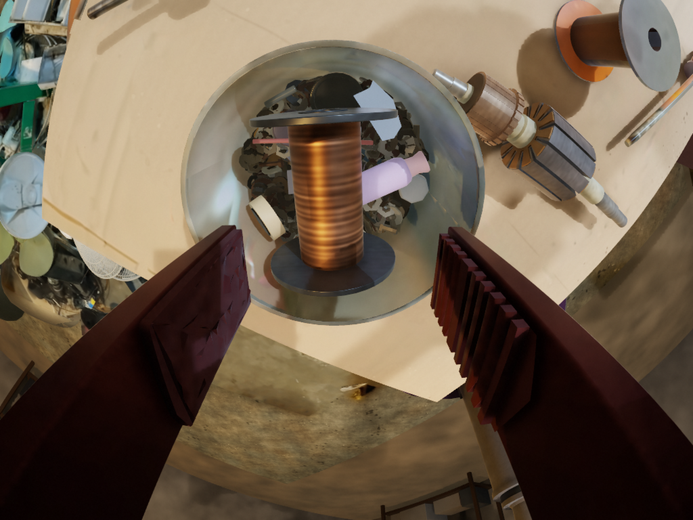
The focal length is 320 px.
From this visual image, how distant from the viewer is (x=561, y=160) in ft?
0.439

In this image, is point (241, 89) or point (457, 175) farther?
point (457, 175)

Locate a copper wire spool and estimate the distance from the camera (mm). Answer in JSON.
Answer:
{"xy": [328, 245], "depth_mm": 121}

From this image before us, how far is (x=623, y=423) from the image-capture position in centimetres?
1.8

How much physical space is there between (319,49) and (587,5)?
0.654 ft

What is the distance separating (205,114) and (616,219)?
25.7 cm

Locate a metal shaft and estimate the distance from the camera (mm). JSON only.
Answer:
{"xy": [105, 7], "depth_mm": 96}

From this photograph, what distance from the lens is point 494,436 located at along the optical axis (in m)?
0.474

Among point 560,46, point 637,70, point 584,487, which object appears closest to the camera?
point 584,487

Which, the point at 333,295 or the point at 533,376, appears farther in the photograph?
the point at 333,295

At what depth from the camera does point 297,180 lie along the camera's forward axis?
0.113m

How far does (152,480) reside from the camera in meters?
0.031

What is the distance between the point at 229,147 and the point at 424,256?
0.338 ft

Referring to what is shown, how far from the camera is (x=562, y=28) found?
12.8 centimetres

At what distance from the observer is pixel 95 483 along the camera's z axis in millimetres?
20

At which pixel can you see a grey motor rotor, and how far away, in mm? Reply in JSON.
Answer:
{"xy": [539, 139], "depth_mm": 139}

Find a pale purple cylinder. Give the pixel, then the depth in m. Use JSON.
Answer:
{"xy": [399, 169], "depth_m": 0.134}

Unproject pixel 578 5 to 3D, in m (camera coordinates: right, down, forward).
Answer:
(0.152, -0.166, 0.116)

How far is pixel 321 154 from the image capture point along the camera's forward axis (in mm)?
104

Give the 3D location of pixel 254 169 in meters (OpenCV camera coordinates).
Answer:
(-0.046, -0.045, 0.148)

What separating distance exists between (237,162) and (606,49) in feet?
0.716
